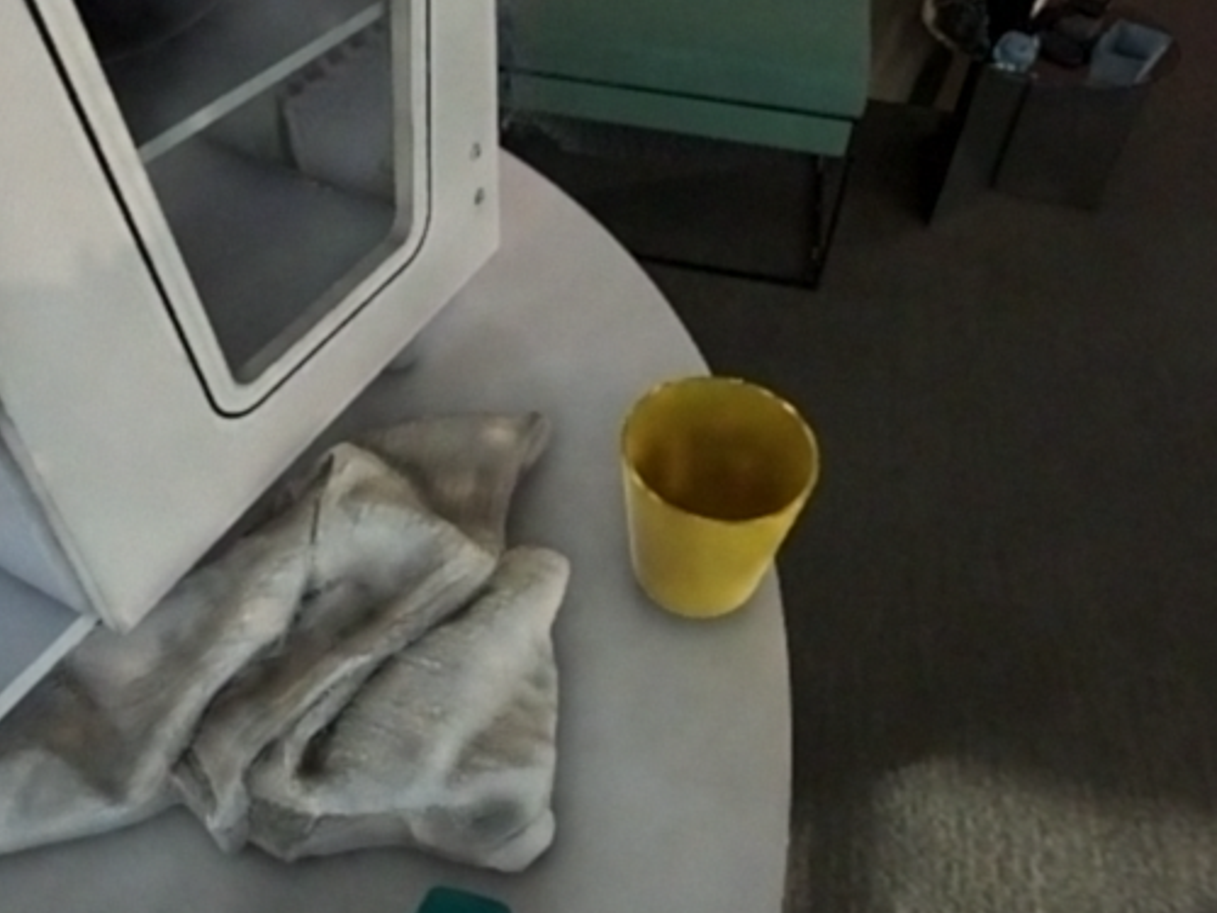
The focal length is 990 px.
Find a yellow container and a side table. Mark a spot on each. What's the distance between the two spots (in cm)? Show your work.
Yellow container: pixel (714, 441), depth ≈ 43.3 cm
Side table: pixel (996, 105), depth ≈ 185.4 cm
Gap across the image ≈ 87.2 cm
Depth gap = 185.4 - 43.3 = 142.1 cm
Total distance = sqrt(gap across the image^2 + depth gap^2) = sqrt(87.2^2 + 142.1^2) = 166.7 cm
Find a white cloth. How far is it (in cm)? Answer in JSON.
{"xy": [419, 602], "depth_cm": 36.6}
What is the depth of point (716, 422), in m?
0.426
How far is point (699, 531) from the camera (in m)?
0.365
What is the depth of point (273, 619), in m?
0.353
